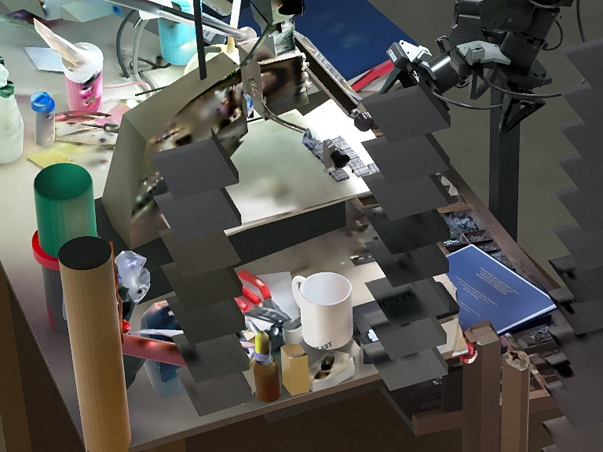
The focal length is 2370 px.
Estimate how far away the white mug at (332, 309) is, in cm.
369.2
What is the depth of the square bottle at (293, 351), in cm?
379.2
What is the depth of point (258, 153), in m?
3.948
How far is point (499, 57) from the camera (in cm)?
362.3
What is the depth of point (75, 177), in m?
3.612
